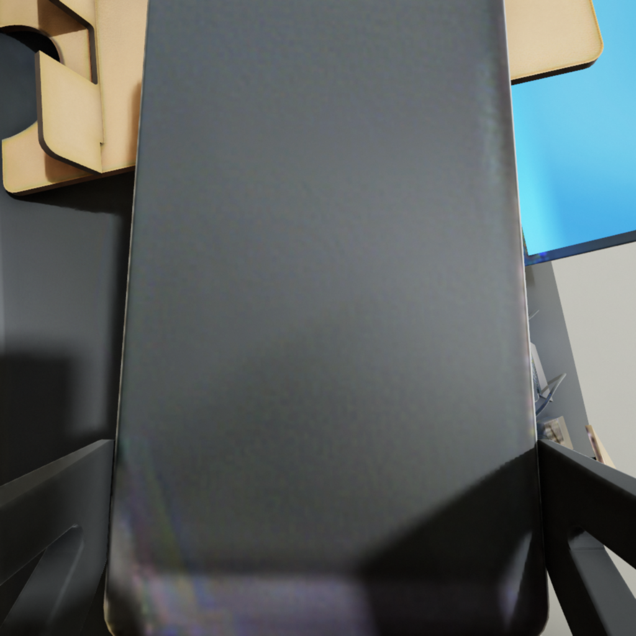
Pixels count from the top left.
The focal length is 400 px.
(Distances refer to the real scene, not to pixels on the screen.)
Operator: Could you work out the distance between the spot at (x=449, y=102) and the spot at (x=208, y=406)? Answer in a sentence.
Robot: That's roughly 7.7 centimetres.
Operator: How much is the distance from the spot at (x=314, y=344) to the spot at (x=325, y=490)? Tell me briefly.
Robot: About 2.7 centimetres.
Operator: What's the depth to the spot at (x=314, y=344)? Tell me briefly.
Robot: 7.5 centimetres or so.
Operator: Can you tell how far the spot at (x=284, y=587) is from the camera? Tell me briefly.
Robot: Close to 7.0 centimetres.
